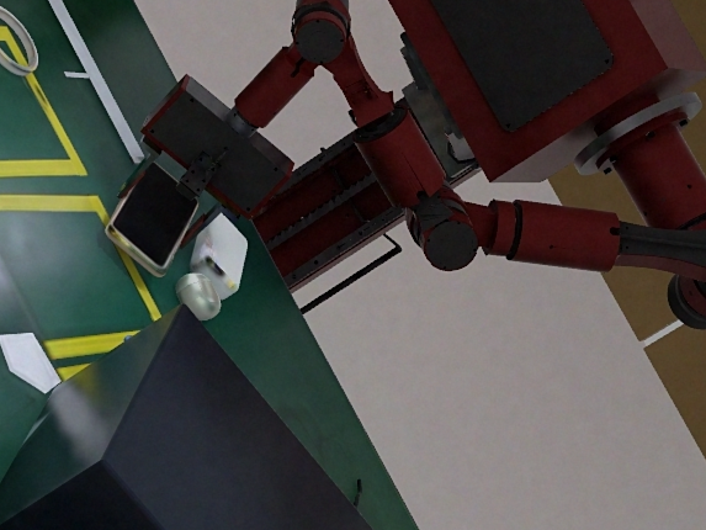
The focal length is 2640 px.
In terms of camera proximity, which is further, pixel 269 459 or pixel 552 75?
pixel 552 75

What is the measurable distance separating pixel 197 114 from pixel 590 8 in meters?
0.575

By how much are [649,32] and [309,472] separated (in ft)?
2.766

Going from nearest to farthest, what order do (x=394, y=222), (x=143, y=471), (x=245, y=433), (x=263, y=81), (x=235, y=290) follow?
(x=143, y=471), (x=245, y=433), (x=263, y=81), (x=235, y=290), (x=394, y=222)

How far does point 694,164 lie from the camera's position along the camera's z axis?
3.264 meters

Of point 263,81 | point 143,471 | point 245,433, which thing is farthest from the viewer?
point 263,81

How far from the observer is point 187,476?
96.43 inches

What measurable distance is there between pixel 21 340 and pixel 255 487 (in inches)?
12.51

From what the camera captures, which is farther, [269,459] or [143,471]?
[269,459]

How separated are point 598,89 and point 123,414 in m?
1.019

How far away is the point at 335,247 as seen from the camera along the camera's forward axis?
366.8cm

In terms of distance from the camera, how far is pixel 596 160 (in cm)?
328.7

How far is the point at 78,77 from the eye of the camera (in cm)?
312.1

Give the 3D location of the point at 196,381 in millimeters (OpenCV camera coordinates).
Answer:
(-152, 113, 2562)

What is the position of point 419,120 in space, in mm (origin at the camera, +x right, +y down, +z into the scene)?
(90, -196, 3575)

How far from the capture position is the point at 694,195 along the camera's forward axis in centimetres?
324.1

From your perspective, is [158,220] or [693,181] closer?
[158,220]

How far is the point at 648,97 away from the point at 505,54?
185mm

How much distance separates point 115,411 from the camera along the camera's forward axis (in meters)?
2.453

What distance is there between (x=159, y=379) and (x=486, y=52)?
3.065 feet

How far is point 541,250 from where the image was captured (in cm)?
311.0

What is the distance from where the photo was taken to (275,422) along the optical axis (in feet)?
8.706

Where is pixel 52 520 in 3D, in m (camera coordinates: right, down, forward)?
(-0.271, 0.231, 2.376)
